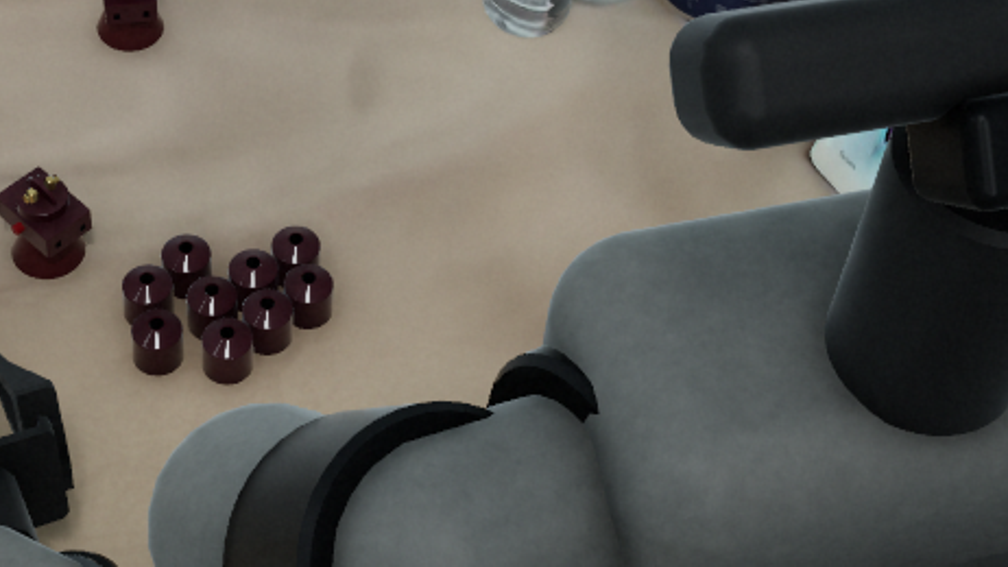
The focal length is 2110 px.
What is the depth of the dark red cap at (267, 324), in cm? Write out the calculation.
Physical size ≈ 3.9 cm
Edges: (267, 290), (267, 355)
Apparent size = 355 − 290 = 65 px
Distance = focal length × physical size ÷ apparent size = 2110 × 3.9 ÷ 65 = 126.6 cm
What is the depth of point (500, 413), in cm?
63.7
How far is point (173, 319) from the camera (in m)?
1.22
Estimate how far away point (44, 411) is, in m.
1.08
